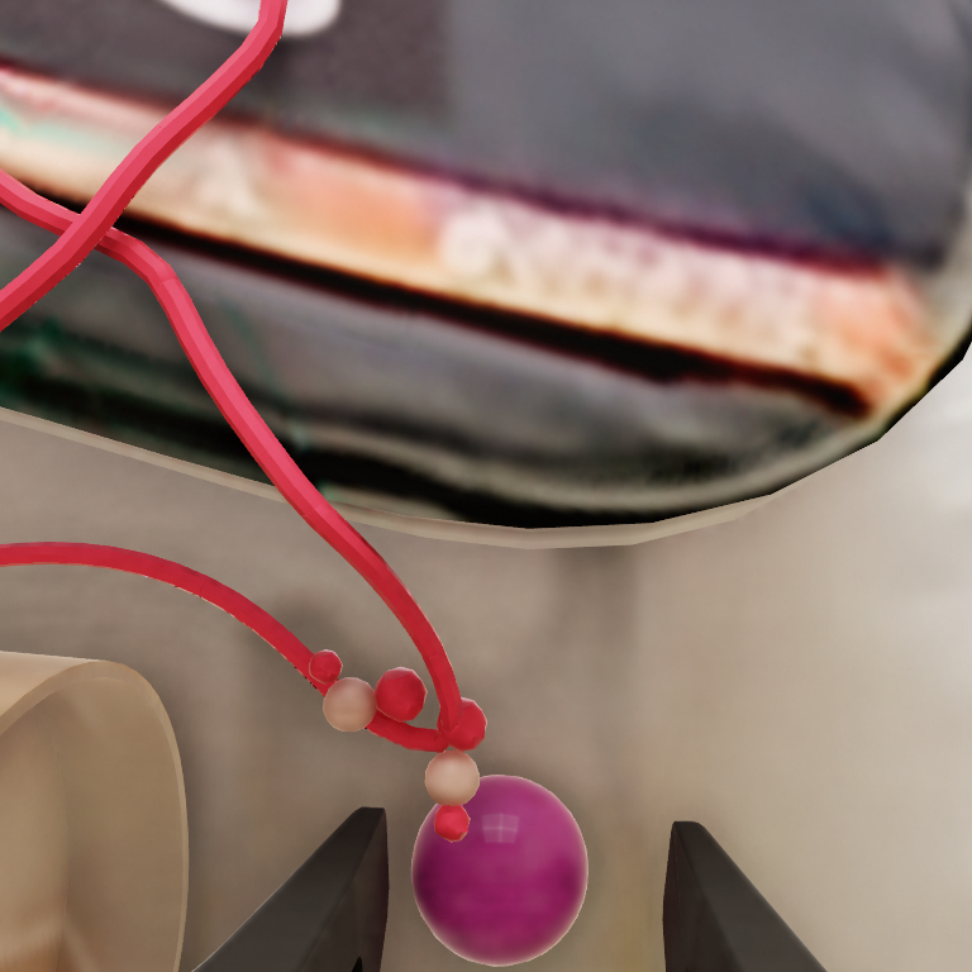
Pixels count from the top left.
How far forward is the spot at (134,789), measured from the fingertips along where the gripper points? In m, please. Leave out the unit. 0.007
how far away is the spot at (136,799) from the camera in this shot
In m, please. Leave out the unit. 0.112
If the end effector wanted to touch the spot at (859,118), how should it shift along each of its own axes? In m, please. right: 0.027; up: 0.076; forward: 0.005
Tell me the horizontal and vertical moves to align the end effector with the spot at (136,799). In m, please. left: 0.047; up: 0.001
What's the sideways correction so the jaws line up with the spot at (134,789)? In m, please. left: 0.047
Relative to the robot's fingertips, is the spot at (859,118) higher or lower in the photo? higher
